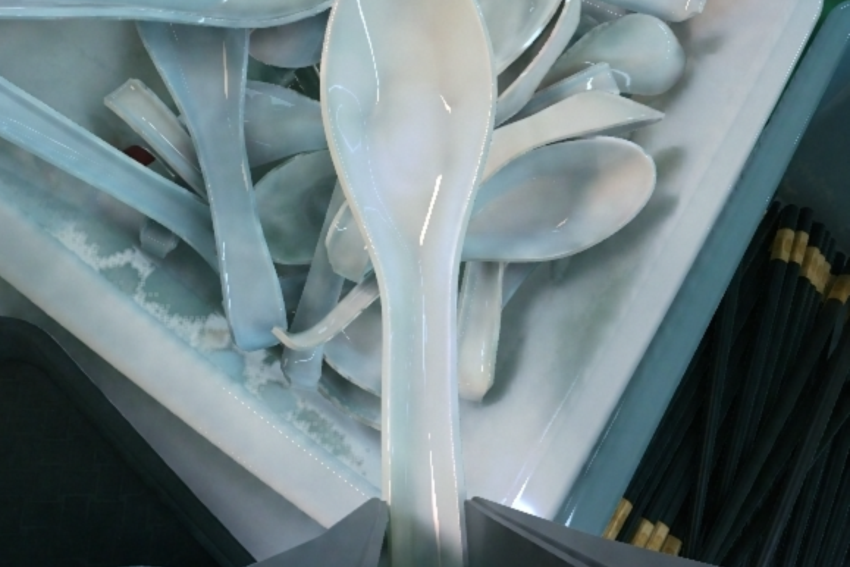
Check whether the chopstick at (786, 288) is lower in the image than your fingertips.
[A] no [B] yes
A

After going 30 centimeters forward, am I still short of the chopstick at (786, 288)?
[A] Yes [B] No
B

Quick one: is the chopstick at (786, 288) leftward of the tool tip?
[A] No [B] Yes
A

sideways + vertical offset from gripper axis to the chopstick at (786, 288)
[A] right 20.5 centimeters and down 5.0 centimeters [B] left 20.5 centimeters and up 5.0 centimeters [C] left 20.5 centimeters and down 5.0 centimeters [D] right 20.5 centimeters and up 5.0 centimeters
A

